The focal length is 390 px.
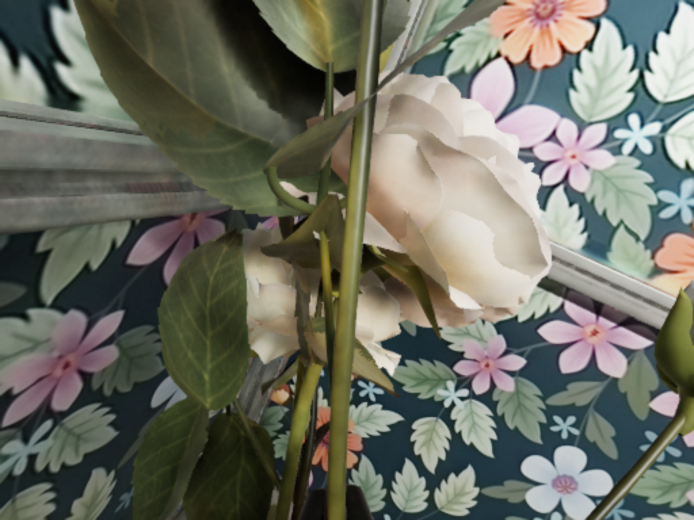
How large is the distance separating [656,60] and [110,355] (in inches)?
18.25

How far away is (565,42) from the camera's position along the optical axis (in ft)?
1.11

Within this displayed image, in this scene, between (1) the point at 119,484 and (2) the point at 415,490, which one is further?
(2) the point at 415,490

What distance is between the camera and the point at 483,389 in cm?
42.7

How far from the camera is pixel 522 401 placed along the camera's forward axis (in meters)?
0.42

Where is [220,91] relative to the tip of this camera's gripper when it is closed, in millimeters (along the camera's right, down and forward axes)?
(-27, -96, 1)

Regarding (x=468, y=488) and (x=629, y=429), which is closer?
(x=629, y=429)

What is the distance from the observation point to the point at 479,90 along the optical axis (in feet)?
1.21

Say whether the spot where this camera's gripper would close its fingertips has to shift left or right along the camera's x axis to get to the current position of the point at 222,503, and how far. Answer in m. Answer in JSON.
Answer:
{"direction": "left", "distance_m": 0.038}

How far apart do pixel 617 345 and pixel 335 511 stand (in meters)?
0.41

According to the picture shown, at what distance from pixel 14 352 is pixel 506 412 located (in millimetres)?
424

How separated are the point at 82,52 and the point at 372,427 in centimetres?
45.0

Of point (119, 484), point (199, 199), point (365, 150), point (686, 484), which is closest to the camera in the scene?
point (365, 150)

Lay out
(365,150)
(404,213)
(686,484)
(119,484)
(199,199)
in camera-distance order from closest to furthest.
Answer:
(365,150) → (404,213) → (199,199) → (119,484) → (686,484)

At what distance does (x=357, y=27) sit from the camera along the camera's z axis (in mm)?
80

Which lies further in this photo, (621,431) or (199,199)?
(621,431)

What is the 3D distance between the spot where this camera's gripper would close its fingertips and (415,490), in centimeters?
45.1

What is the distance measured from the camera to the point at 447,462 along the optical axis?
455 millimetres

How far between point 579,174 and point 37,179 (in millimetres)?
390

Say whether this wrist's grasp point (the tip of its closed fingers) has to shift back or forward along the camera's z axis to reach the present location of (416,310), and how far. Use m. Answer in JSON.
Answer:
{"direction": "forward", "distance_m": 0.042}

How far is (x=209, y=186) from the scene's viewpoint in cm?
8.4

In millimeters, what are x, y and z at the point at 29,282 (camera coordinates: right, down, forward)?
(-135, 9, 167)

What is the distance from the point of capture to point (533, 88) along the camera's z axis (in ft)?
1.16

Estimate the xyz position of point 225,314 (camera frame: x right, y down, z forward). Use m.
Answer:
(-0.035, 0.016, 0.114)

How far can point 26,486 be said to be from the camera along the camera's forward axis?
0.23m

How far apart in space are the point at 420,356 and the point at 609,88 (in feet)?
1.01

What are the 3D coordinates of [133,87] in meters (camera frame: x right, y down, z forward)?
(-0.041, -0.033, 0.076)
